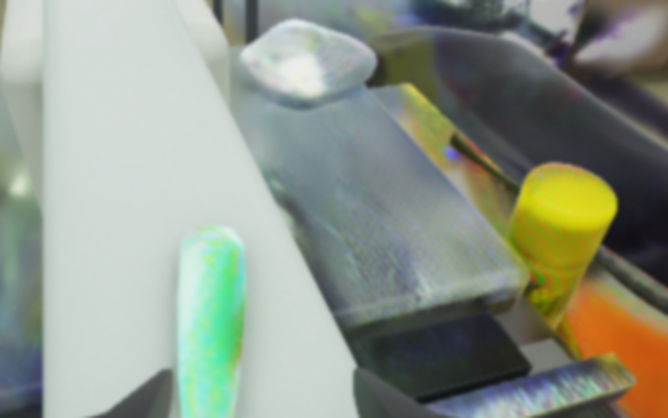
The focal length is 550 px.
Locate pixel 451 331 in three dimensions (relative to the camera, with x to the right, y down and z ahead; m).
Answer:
(0.083, 0.090, 0.429)

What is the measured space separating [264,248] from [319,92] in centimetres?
45.5

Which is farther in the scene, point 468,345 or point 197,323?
point 468,345

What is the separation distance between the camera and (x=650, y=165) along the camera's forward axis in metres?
1.347

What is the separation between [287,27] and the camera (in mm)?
677

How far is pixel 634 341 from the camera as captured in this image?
0.566m

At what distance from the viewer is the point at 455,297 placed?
1.508 feet

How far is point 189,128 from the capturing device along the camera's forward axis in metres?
0.242

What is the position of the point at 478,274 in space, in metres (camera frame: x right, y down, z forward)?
(0.112, 0.052, 0.471)

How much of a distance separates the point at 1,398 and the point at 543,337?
42.1 centimetres

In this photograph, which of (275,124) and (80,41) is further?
(275,124)

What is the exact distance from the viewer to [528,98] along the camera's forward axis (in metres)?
1.490

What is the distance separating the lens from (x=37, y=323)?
14.73 inches

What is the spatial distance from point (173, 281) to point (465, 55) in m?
1.638

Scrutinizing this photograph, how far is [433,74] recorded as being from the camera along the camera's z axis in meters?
1.592

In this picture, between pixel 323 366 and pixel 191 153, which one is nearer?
pixel 323 366

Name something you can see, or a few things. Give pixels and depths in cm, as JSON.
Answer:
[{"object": "yellow cylinder", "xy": [553, 212], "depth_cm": 47.3}]

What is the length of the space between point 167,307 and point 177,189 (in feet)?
0.191
